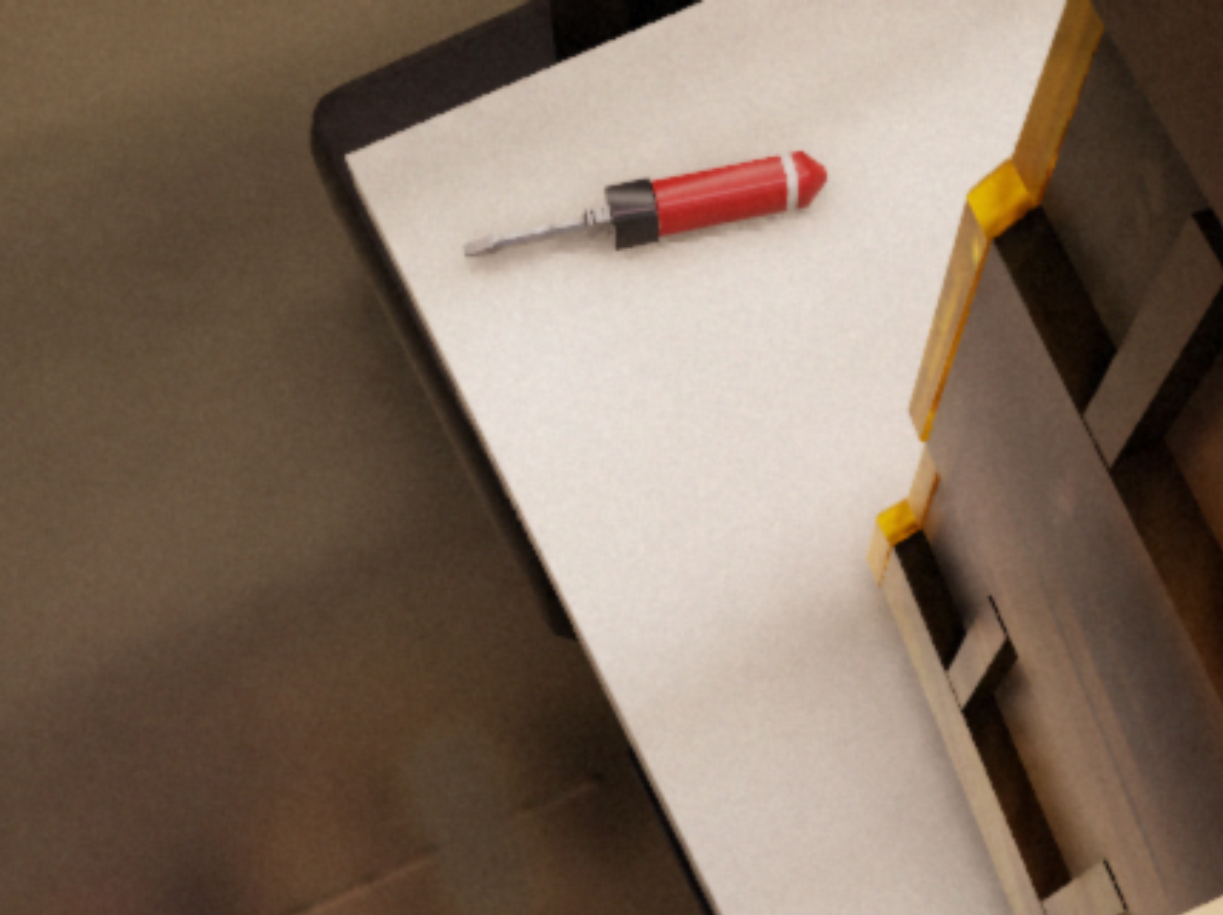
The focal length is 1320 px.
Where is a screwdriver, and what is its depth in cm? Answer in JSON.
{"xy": [625, 212], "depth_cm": 52.8}
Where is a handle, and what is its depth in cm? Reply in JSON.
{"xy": [785, 183], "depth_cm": 52.5}
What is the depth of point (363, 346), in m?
1.325
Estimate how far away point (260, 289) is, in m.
1.381
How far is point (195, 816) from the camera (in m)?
1.135
